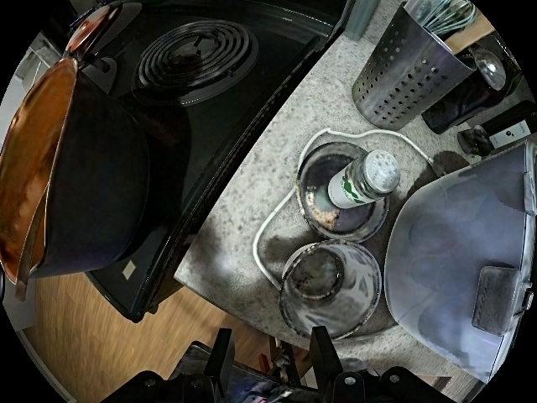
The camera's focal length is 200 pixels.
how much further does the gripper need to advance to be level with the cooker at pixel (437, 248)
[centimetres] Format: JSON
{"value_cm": 4}
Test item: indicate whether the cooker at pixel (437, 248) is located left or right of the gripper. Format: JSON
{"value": "right"}
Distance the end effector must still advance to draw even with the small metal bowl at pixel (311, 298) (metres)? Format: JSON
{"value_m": 0.14}
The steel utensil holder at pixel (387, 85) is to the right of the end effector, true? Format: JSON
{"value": true}
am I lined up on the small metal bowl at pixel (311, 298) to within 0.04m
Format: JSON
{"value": false}
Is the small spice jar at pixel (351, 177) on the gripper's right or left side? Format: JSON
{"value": "right"}
